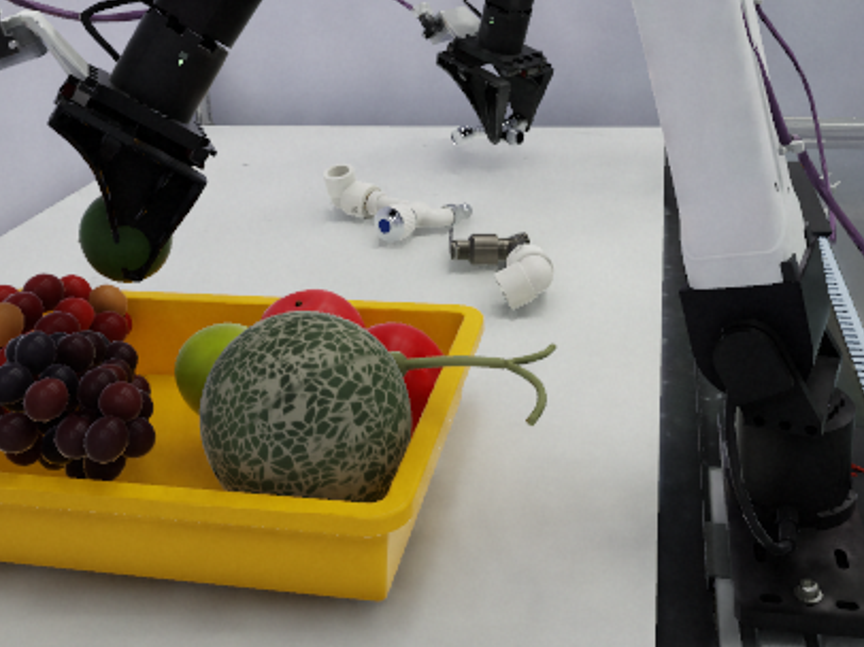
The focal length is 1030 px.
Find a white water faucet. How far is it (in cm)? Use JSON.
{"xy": [386, 209], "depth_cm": 101.7}
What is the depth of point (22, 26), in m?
0.619
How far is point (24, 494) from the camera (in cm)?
53.8
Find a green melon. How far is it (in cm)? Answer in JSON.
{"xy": [309, 371], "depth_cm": 53.6}
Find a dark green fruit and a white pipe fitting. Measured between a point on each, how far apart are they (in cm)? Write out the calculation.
Dark green fruit: at (105, 245), depth: about 64.7 cm
White pipe fitting: at (528, 279), depth: about 84.9 cm
Offset in the image plane: about 28.4 cm
Depth offset = 84.9 - 64.7 = 20.2 cm
Distance = sqrt(offset in the image plane^2 + depth offset^2) = sqrt(28.4^2 + 20.2^2) = 34.9 cm
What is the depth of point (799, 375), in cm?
52.5
